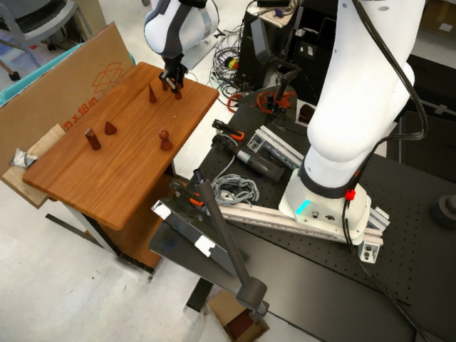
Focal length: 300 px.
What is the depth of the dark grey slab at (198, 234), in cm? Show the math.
True size ≈ 6.2 cm
Endpoints: (192, 242), (207, 225)
Size in the image = √((207 − 192)² + (242 − 225)²) = 23 px
Distance from the camera = focal length × true size / size in the image = 300 × 6.2 / 23 = 80.9 cm
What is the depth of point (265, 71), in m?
2.026
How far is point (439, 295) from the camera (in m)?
0.746
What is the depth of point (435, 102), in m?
1.832
